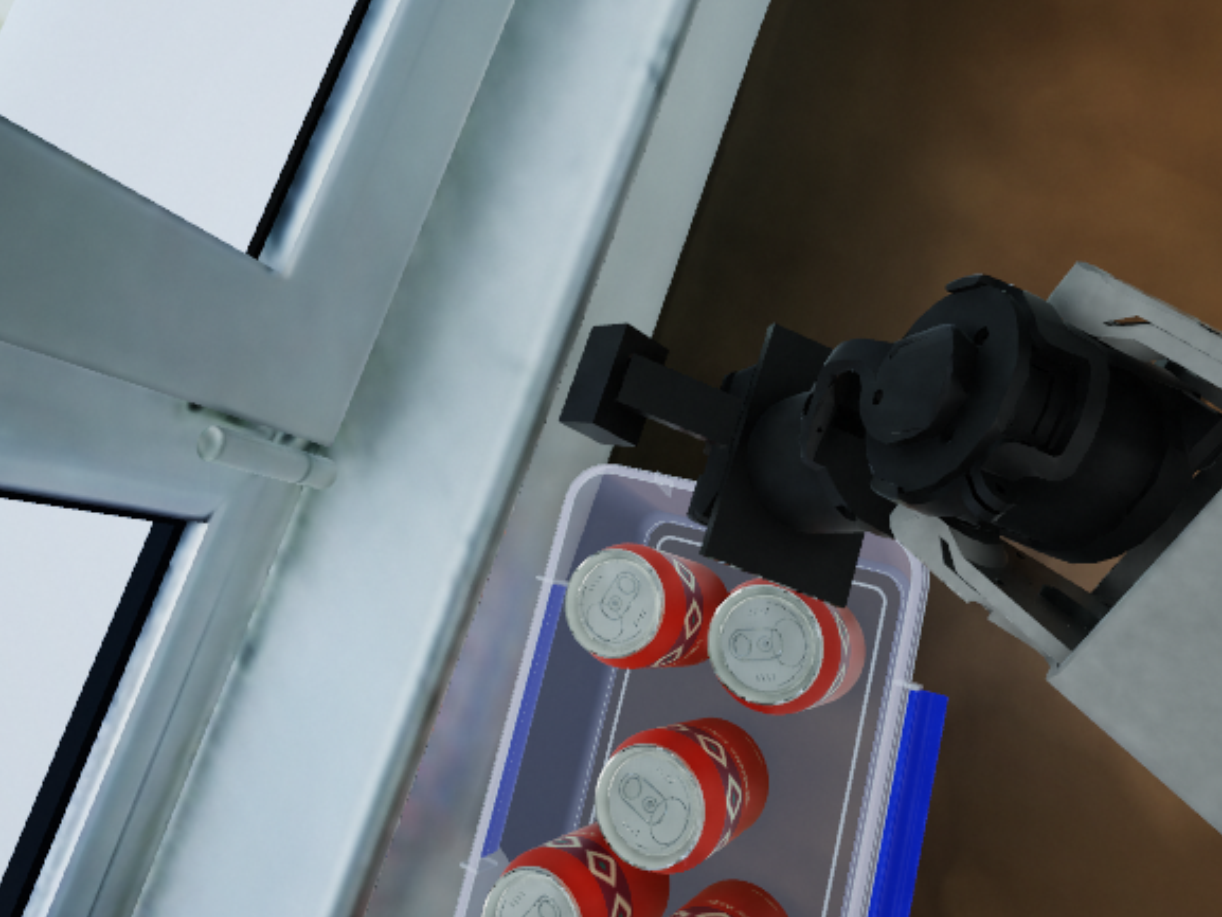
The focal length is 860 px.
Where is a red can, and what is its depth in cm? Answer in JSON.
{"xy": [651, 619], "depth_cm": 43.3}
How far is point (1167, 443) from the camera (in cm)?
21.6
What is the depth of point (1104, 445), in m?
0.21
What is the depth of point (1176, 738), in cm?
19.4
